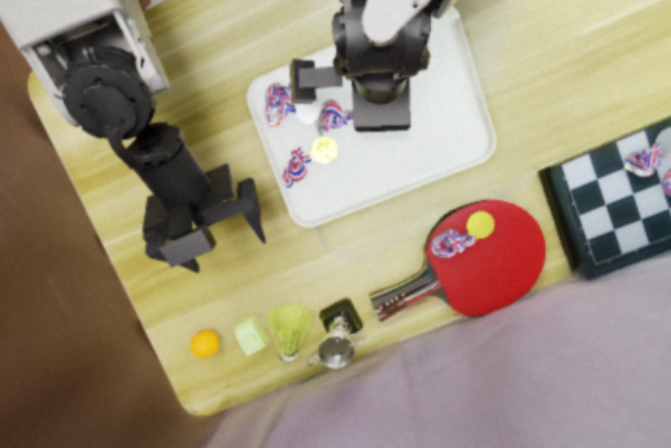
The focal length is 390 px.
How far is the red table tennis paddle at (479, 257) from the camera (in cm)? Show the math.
True size ≈ 27.4 cm
Endpoints: (373, 311), (540, 227)
Apparent size = √((540 − 373)² + (311 − 227)²) = 187 px
Distance = focal length × true size ÷ apparent size = 390 × 27.4 ÷ 187 = 57.1 cm
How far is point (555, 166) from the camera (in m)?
0.53
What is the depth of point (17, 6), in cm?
30.6
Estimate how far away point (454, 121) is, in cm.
56.5
